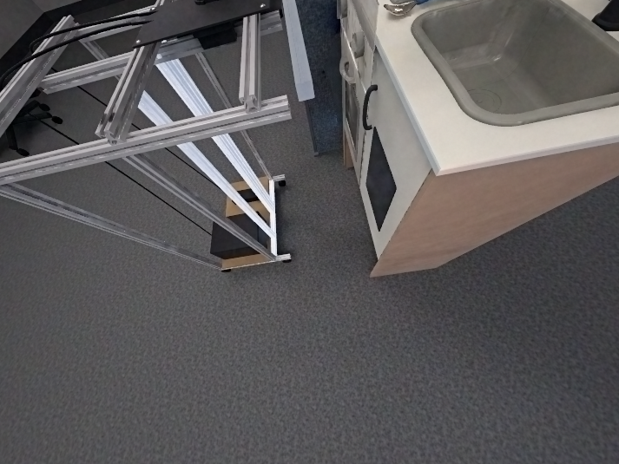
Prompt: Which is the closer of the two, the sink basin near <529, 80> or the spot at pixel <472, 336>?
Response: The nearer one is the sink basin near <529, 80>.

Prompt: Estimate how far the oven door near <355, 123> lies from the sink basin near <529, 80> in the physical scene.
Response: Estimated: 36.4 cm.

Prompt: Quick one: depth of the spot at pixel <569, 193>?
Response: About 27.6 cm from the camera.

